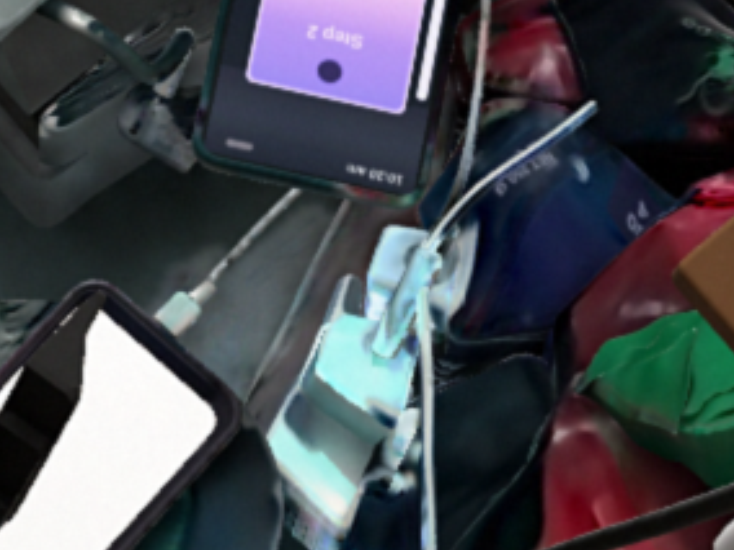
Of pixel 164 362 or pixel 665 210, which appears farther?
pixel 665 210

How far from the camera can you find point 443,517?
145.5cm

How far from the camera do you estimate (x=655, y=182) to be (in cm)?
155.2

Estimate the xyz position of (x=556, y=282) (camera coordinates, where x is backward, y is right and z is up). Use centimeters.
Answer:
(-148.9, 7.3, -0.3)

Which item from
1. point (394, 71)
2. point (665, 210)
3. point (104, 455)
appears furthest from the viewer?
point (665, 210)

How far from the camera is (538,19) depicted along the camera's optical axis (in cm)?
153.5

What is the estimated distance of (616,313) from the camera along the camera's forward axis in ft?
4.836

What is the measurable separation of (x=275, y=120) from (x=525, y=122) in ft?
0.742

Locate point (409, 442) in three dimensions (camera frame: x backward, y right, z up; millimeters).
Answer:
(-1482, 16, -64)

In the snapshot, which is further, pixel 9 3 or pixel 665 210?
pixel 665 210

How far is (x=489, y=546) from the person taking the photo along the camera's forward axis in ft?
4.705

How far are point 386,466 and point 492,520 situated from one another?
58mm

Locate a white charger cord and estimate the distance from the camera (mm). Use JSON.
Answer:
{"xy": [422, 316], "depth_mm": 1457}

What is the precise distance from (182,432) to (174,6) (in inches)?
6.31

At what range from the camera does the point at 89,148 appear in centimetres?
148.2

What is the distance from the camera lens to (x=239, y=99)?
1309 mm

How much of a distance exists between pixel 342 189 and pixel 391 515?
201 millimetres

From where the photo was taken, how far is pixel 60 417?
3.994ft
